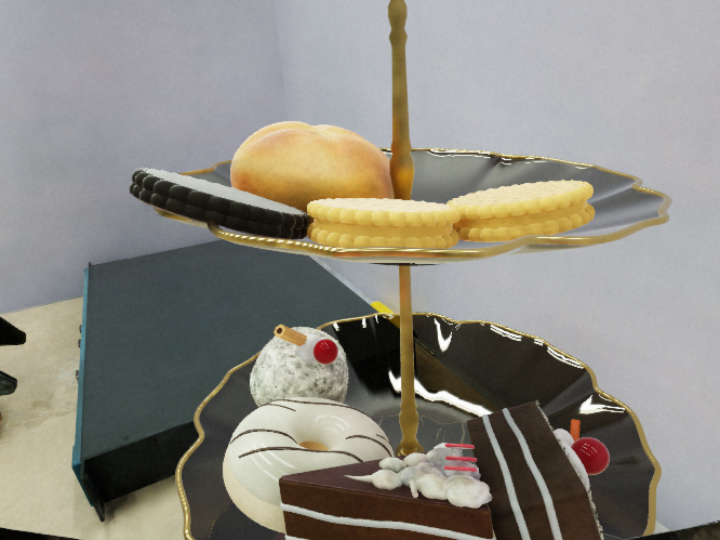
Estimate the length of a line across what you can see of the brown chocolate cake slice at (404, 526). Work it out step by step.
Real size ≈ 7.1 cm
Opposite edges: (285, 539), (491, 518)
Apparent size = √((491 − 285)² + (539 − 518)²) = 207 px
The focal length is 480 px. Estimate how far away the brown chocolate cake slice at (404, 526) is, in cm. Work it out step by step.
Distance from the camera = focal length × real size ÷ apparent size = 480 × 7.1 ÷ 207 = 16.5 cm
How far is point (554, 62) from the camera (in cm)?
33.0
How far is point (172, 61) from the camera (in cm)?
71.5
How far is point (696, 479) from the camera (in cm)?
30.8
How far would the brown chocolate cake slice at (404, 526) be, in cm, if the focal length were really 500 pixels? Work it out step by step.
Distance from the camera = focal length × real size ÷ apparent size = 500 × 7.1 ÷ 207 = 17.1 cm
